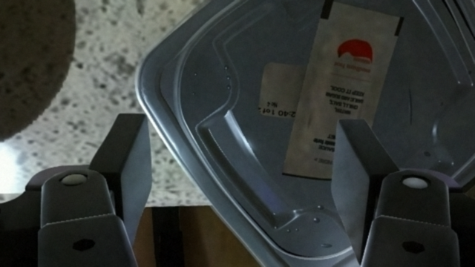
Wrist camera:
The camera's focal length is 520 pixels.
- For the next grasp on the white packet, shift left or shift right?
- Right.
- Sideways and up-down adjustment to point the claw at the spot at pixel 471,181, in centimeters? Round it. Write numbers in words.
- Right: twelve centimetres; down: seven centimetres.
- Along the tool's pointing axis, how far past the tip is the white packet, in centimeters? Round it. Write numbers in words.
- Ten centimetres.
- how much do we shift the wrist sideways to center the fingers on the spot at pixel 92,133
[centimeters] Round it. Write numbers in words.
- Left: nine centimetres.
